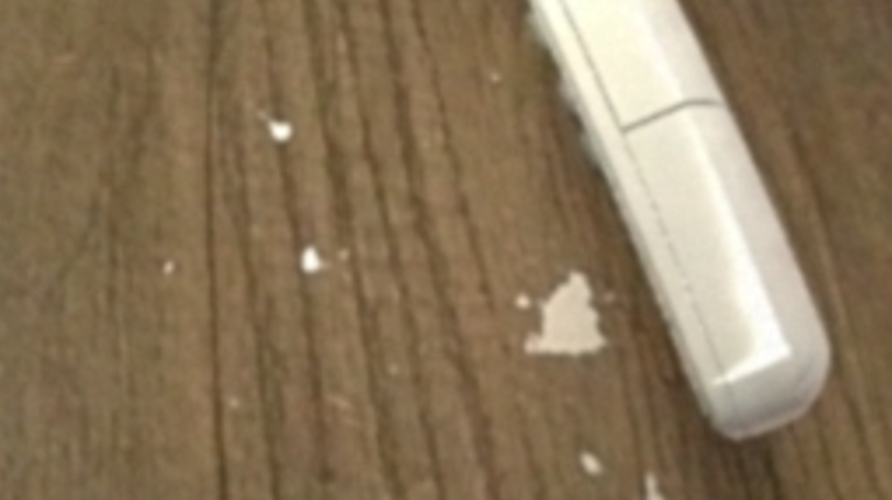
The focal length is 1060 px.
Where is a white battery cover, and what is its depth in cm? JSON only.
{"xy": [708, 166], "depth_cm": 11.3}
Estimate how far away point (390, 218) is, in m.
0.233
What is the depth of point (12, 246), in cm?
20.5
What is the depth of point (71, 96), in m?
0.220
